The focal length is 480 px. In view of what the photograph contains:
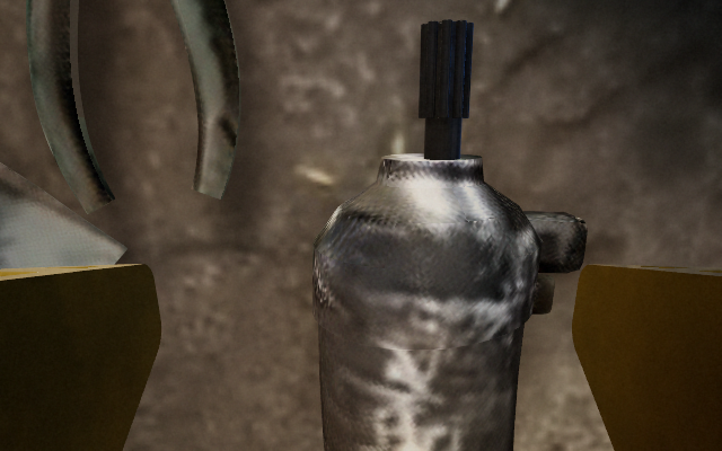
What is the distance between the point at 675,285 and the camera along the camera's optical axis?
5.5 centimetres

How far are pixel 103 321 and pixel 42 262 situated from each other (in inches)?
3.90

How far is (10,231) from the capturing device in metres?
0.139

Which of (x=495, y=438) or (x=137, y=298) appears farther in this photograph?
(x=495, y=438)

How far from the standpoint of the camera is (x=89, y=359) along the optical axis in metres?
0.060

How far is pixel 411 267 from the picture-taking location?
0.096 meters

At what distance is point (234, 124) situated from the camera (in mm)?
122

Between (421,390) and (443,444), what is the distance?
0.014m

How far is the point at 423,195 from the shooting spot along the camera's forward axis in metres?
0.105

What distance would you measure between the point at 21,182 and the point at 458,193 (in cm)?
12.2

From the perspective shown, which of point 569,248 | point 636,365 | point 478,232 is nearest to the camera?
point 636,365

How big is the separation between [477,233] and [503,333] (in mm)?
23

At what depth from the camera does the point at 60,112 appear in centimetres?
11.9

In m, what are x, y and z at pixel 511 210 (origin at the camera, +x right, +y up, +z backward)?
(0.034, 0.003, -0.109)

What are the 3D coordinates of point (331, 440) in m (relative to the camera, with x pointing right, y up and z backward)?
(-0.007, -0.052, -0.117)

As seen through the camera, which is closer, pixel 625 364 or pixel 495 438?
pixel 625 364

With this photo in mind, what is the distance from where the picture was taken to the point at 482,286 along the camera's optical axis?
98 millimetres
